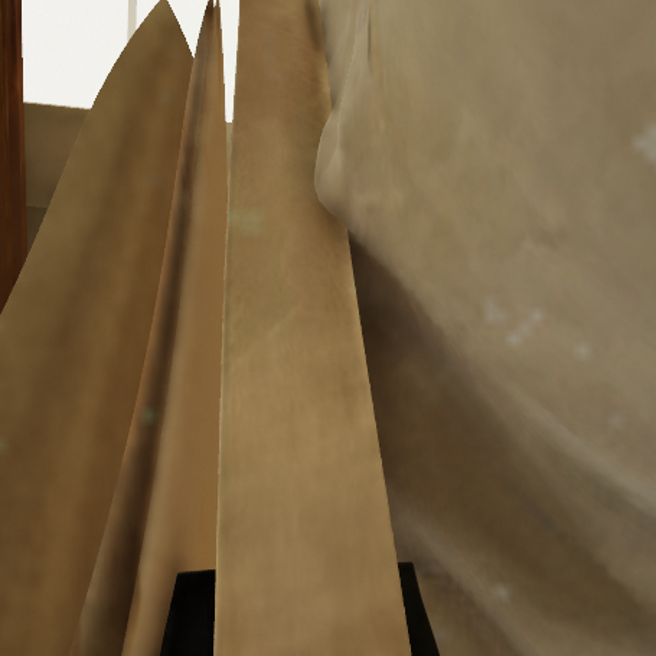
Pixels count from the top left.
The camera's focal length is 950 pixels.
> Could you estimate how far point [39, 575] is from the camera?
14.3 cm
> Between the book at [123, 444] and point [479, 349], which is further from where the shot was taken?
The book at [123, 444]
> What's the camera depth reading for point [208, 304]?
18.9 cm
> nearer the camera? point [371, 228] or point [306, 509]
Point [306, 509]
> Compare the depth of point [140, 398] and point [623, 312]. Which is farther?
Point [140, 398]
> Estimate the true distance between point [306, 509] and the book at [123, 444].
6.5 cm
